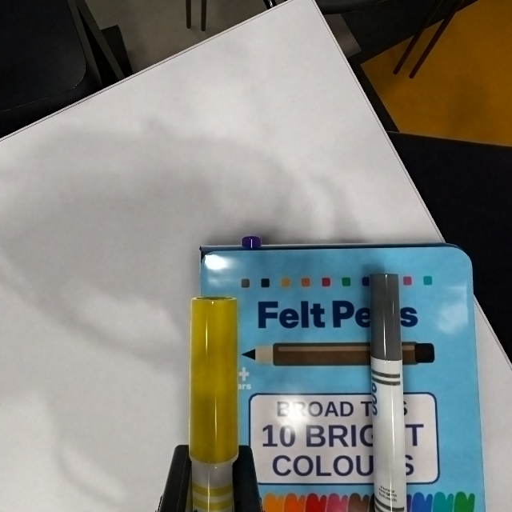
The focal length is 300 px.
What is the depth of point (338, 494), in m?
0.166
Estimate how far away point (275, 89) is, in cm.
20.1
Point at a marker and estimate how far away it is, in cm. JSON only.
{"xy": [208, 486], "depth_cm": 8.4}
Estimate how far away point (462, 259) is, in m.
0.175
